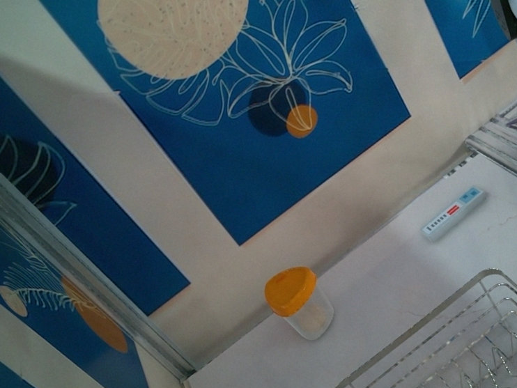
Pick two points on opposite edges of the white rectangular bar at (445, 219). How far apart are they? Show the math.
Actual size ≈ 13.6 cm
Edges: (425, 236), (481, 190)
Apparent size = √((481 − 425)² + (236 − 190)²) = 72 px
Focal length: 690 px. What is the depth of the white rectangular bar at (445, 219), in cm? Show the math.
Depth = focal length × actual size ÷ apparent size = 690 × 13.6 ÷ 72 = 130.3 cm
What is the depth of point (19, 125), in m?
1.047
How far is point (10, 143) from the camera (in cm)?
105.2
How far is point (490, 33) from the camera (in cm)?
135.8
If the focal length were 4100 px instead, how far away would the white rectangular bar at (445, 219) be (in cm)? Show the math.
Depth = focal length × actual size ÷ apparent size = 4100 × 13.6 ÷ 72 = 774.4 cm
